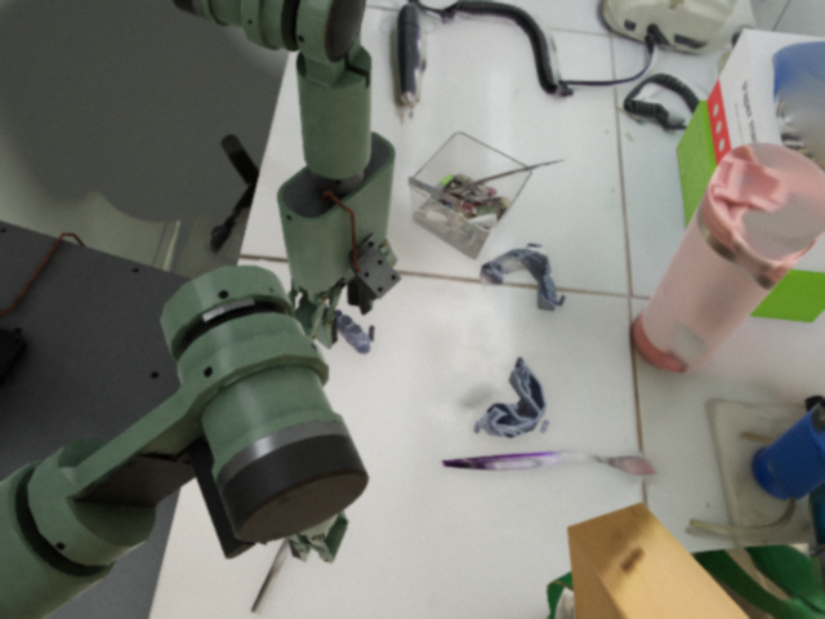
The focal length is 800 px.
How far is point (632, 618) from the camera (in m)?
0.386
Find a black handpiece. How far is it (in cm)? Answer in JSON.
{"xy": [409, 83], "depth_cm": 92.2}
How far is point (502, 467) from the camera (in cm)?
69.4
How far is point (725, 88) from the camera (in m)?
0.810
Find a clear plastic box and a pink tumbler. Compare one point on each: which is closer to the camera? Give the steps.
Clear plastic box: pixel (462, 239), depth ≈ 80.5 cm
Pink tumbler: pixel (703, 297), depth ≈ 65.8 cm
Comparison: 65.8 < 80.5
Closer to the camera: pink tumbler
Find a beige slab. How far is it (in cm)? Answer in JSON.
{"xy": [741, 485], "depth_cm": 70.6}
